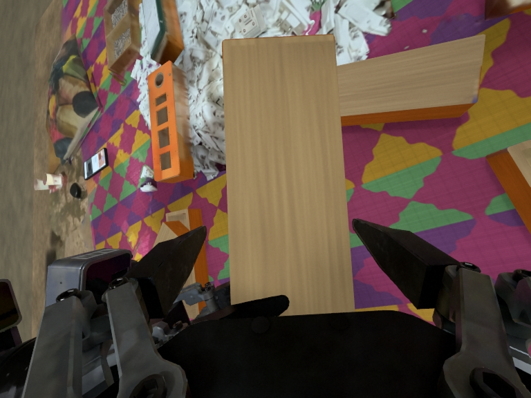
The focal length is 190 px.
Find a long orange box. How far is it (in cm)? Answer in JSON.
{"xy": [170, 103], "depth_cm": 37.8}
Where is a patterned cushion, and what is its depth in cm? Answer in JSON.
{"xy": [73, 88], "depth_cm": 69.0}
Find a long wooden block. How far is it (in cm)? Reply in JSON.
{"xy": [288, 250], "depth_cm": 11.7}
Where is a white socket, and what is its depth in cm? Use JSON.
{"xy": [255, 24], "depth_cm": 33.4}
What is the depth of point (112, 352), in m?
0.10
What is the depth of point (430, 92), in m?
0.23
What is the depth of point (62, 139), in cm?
75.4
